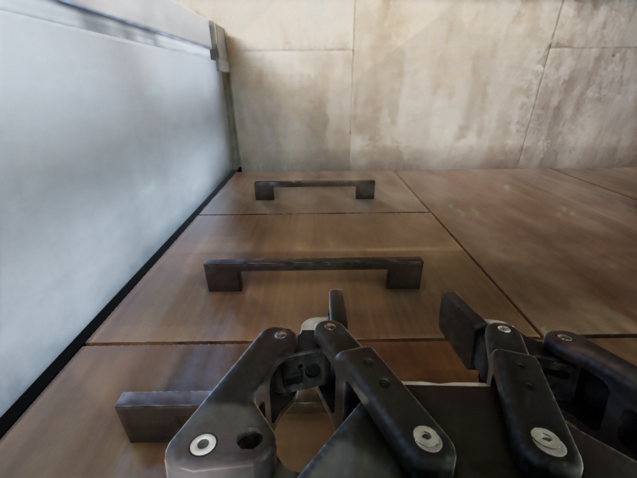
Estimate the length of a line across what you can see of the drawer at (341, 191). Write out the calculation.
Actual span ≈ 38.5 cm
Edges: (217, 193), (411, 191)
Apparent span = √((411 - 217)² + (193 - 191)²) = 194 px
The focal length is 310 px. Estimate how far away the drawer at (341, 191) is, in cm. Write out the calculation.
Distance from the camera = focal length × actual span / apparent span = 310 × 38.5 / 194 = 61.5 cm
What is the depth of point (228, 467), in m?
0.066
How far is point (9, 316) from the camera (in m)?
0.217
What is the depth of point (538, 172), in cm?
74.4
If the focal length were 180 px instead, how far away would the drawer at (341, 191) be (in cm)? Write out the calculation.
Distance from the camera = focal length × actual span / apparent span = 180 × 38.5 / 194 = 35.7 cm
